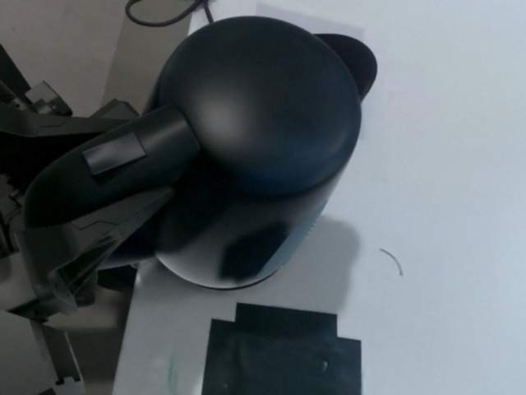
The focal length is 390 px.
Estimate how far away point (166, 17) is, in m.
1.41
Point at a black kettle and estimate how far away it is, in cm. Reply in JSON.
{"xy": [236, 104], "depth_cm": 19.9}
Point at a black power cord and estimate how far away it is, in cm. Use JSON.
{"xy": [179, 16], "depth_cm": 48.8}
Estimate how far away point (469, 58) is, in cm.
54.4
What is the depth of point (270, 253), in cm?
26.4
